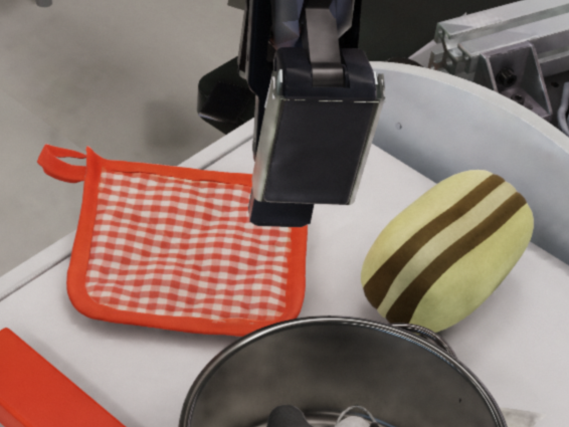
- Is it the spot at pixel (x=11, y=205) or the yellow plush near (x=470, y=242) that's closer to the camera?
- Comparing the spot at pixel (x=11, y=205) with the yellow plush near (x=470, y=242), the nearer to the camera is the yellow plush near (x=470, y=242).
- i need the depth for the red checked cloth near (x=150, y=268)
Measure in centimetres.
- The scene depth at the red checked cloth near (x=150, y=268) is 66 cm.
- Find the distance between the spot at pixel (x=266, y=309) and the camera. Measure in centimetres.
- The scene depth at the spot at pixel (x=266, y=309) is 65 cm.
- How far off is the spot at pixel (x=245, y=374) from the yellow plush near (x=470, y=242) in centimetres?
- Measured point to point, the yellow plush near (x=470, y=242) and the spot at pixel (x=245, y=374) are 12 cm apart.
- Camera distance of the spot at pixel (x=331, y=67) in centimetres?
- The estimated depth of the spot at pixel (x=331, y=67) from the camera is 43 cm.
